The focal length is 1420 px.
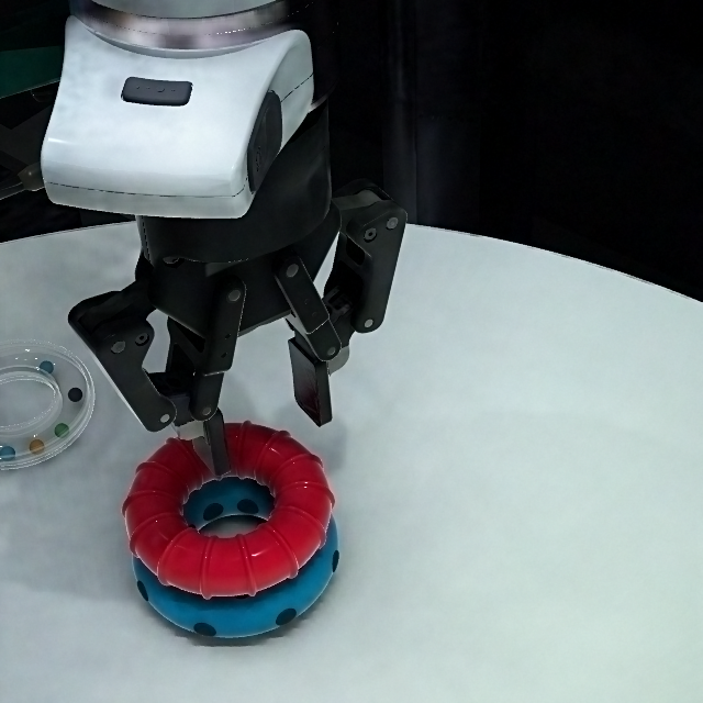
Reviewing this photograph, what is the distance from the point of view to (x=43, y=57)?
52.1cm

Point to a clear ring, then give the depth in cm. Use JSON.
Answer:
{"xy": [30, 446], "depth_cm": 71.3}

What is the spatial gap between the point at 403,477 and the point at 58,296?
240mm

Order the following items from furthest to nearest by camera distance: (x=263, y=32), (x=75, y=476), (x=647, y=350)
(x=647, y=350) → (x=75, y=476) → (x=263, y=32)

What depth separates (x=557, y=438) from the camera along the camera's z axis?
0.731 meters

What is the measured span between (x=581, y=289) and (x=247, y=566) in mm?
293

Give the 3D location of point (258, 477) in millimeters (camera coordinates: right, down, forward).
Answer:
(-43, 59, 663)

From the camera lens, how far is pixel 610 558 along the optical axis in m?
0.676

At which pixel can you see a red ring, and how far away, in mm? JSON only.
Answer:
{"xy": [296, 523], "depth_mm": 627}

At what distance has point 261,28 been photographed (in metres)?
0.447

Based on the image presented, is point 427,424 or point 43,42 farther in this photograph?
point 427,424

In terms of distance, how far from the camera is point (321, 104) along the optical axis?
0.504 metres

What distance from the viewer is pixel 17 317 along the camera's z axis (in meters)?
0.807

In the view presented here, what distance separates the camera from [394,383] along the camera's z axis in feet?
2.498

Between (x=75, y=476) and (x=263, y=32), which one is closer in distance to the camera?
(x=263, y=32)

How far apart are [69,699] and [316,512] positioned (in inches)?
5.38

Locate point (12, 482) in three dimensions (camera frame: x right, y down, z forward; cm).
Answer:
(-17.1, 6.6, 72.0)

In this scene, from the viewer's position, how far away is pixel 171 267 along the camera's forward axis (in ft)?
1.726

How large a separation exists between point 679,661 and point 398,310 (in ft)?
0.859
